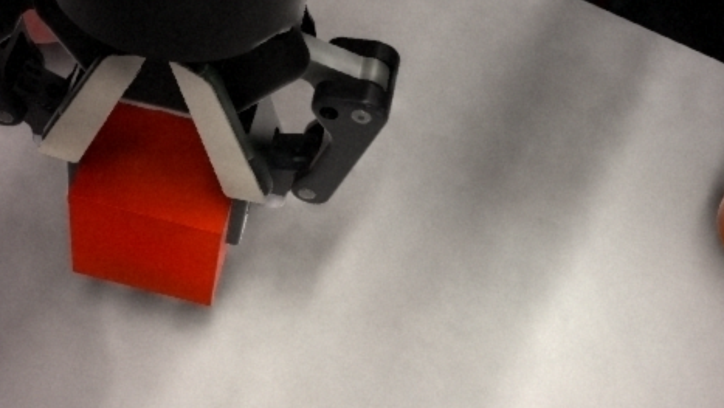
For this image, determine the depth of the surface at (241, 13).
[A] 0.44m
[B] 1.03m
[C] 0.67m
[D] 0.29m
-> [D]
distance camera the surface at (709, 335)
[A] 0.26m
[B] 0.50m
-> [B]
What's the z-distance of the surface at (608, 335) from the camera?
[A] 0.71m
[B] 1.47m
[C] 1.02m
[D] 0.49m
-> [D]
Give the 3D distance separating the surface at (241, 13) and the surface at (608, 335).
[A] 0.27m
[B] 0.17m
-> [A]
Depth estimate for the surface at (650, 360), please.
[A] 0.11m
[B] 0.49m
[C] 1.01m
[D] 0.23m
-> [B]
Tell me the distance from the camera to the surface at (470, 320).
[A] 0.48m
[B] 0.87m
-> [A]
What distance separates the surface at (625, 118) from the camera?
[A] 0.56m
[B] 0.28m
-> [A]
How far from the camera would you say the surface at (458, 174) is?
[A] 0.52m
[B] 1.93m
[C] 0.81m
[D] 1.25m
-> [A]
